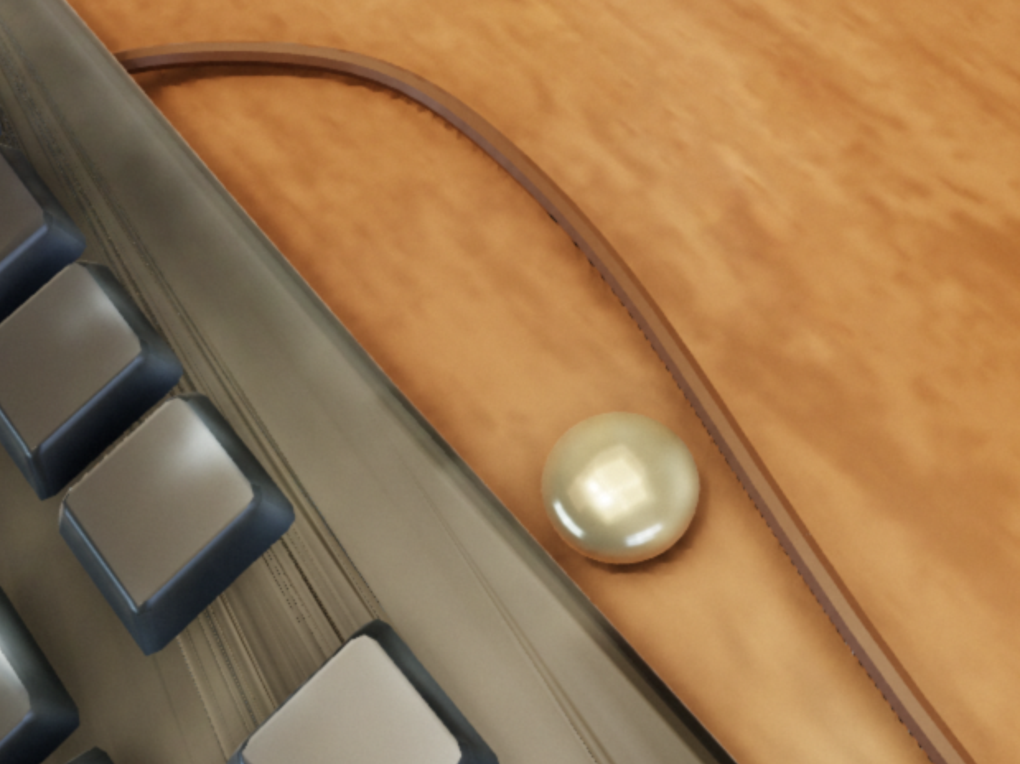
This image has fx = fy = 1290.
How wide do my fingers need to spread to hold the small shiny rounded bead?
1.7 cm

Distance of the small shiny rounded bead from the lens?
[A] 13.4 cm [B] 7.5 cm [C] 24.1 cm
A

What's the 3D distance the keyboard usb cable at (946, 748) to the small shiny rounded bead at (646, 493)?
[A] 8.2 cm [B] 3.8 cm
B

